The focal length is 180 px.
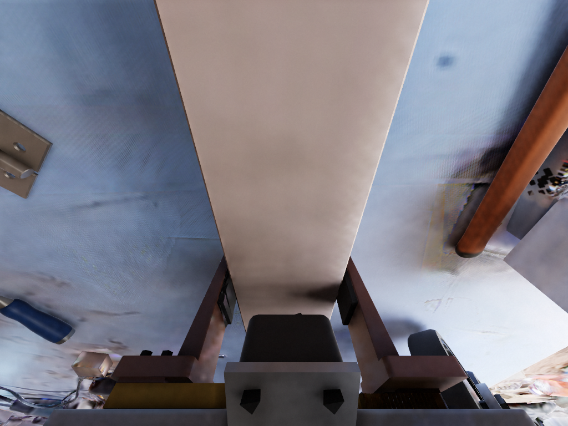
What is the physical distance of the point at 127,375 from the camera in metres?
0.064

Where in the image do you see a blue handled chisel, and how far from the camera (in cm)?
[17,312], 26.5 cm

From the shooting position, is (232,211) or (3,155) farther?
(3,155)

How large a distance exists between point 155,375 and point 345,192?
0.307 feet

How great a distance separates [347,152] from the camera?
0.199 feet

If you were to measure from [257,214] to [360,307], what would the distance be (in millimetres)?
67

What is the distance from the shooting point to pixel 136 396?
0.199 feet

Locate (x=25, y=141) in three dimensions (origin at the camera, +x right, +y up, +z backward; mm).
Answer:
(-200, 55, -143)

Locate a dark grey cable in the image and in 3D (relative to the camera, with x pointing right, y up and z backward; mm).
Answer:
[77, 392], at (-574, -500, -513)

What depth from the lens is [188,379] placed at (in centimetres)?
6.6

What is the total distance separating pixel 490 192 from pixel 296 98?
0.214m

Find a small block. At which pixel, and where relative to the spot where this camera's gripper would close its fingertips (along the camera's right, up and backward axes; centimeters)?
(97, 361), offset (-39.4, -27.7, -25.9)

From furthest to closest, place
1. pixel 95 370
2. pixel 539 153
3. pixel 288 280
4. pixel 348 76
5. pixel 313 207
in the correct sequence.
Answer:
pixel 95 370
pixel 539 153
pixel 288 280
pixel 313 207
pixel 348 76

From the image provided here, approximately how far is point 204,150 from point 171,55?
0.024 m

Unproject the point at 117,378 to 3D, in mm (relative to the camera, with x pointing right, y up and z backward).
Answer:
(-59, -59, -65)

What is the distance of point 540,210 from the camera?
0.165 m

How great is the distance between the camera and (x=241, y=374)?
0.119ft

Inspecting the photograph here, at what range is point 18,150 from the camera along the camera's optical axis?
0.147 meters

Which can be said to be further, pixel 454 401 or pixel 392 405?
pixel 454 401

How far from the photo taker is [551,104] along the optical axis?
12.0 centimetres
